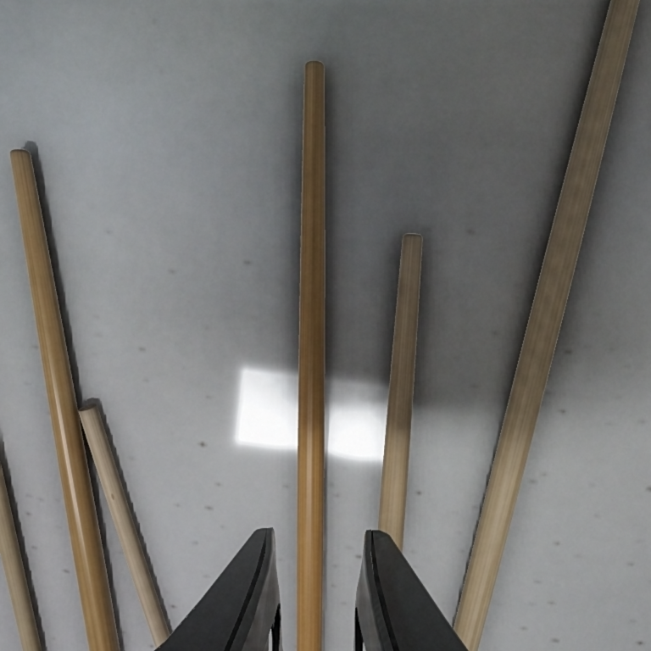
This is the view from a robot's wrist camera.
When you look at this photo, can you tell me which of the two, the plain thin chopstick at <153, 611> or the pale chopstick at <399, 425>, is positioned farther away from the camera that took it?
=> plain thin chopstick
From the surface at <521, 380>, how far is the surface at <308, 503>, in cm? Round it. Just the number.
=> 6
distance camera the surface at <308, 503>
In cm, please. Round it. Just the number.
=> 13
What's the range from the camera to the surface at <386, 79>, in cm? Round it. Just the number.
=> 11
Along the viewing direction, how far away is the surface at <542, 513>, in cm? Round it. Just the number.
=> 13
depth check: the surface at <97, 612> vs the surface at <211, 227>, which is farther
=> surface at <97, 612>
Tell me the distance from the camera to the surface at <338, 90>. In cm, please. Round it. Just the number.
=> 11
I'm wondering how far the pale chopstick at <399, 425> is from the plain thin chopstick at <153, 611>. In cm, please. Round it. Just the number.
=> 9
